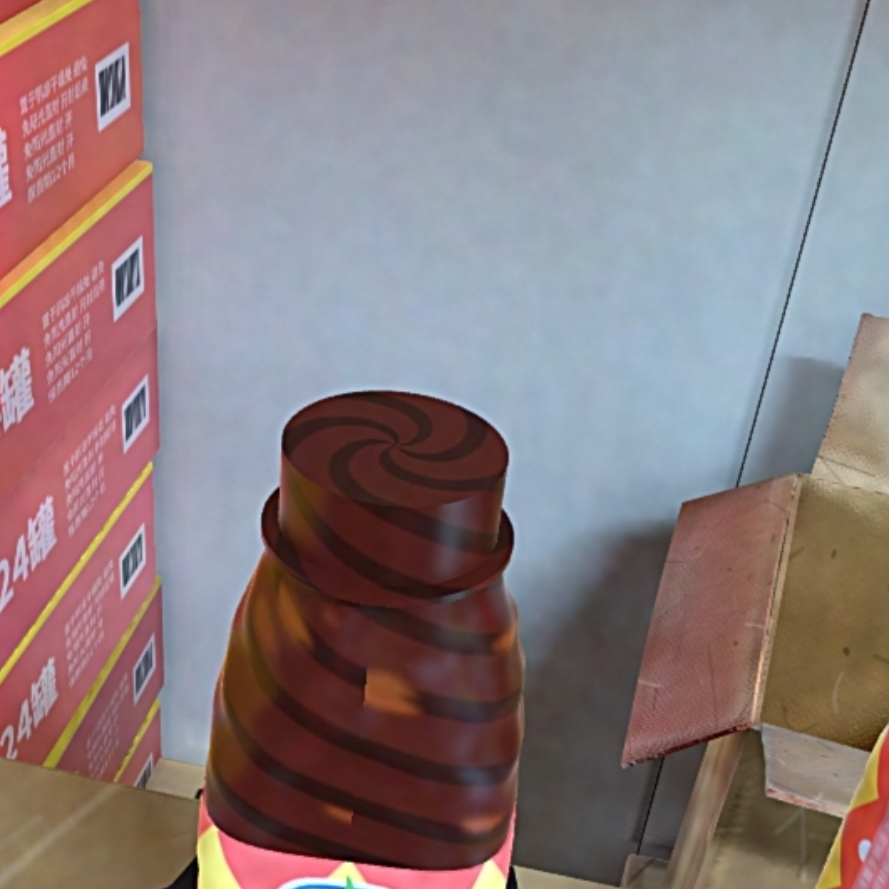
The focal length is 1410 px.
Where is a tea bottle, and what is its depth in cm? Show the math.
Location: (379, 831)
Edges: (202, 795), (513, 832)
Size in the image = √((513 - 202)² + (832 - 795)²) = 313 px
Real size ≈ 5.1 cm
Depth = focal length × real size / size in the image = 1410 × 5.1 / 313 = 23.0 cm
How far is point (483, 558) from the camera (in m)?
0.210
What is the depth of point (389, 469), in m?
0.203
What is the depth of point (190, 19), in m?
0.737
